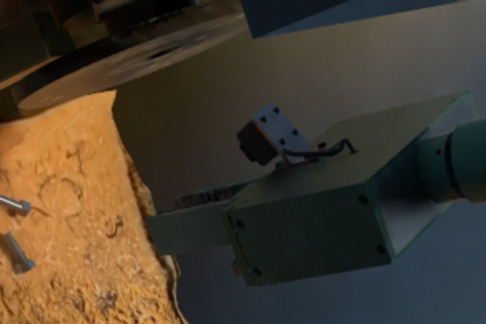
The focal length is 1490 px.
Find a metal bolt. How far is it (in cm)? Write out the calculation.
Pixel: (18, 254)
Endpoints: (5, 234), (29, 270)
Span in pixels = sqrt((29 - 5)**2 + (270 - 234)**2) = 43 px
Real span ~ 2.7 cm
Distance = focal length * real span / span in pixels = 1490 * 2.7 / 43 = 93.6 cm
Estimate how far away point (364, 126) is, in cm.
84.8
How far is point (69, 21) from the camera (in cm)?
73.1
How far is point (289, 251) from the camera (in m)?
0.760
